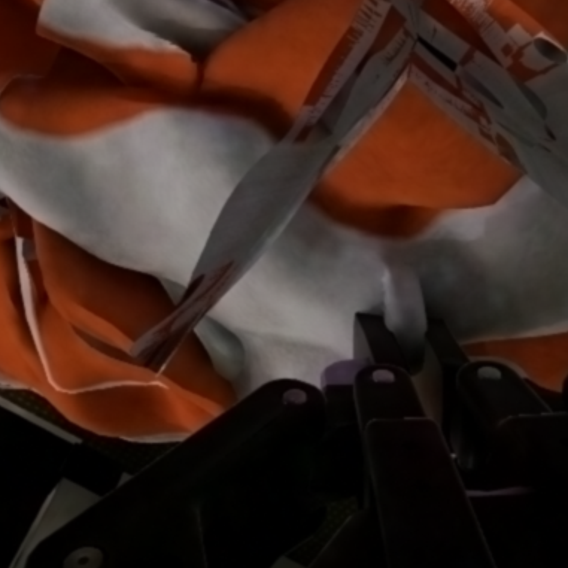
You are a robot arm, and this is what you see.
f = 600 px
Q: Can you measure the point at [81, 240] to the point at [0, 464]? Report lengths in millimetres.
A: I get 1669 mm.
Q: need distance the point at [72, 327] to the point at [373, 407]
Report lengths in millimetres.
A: I get 143 mm.
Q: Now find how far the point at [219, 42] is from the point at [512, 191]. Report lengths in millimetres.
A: Roughly 91 mm in a straight line.
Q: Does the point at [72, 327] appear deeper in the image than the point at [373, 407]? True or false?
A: true
